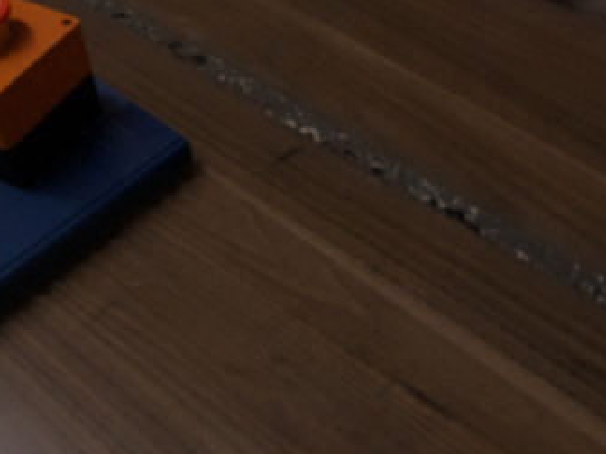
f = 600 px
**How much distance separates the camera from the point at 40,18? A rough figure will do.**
32 centimeters

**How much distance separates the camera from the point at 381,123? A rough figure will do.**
42 centimeters

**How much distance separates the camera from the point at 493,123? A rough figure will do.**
43 centimeters

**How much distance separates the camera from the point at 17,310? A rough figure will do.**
31 centimeters

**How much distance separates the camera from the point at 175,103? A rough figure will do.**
42 centimeters

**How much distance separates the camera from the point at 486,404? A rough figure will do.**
30 centimeters

